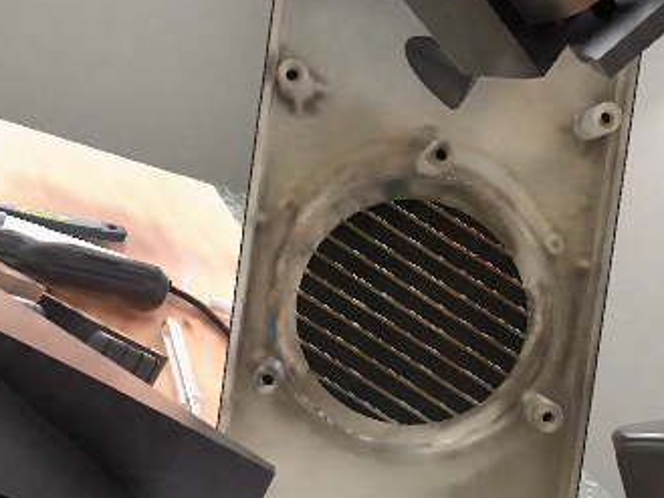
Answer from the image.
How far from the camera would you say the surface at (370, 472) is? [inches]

4.9 in

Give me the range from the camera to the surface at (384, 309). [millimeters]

124 mm

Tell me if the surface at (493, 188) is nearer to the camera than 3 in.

No

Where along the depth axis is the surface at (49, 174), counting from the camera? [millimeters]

430 mm

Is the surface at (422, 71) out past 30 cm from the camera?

No

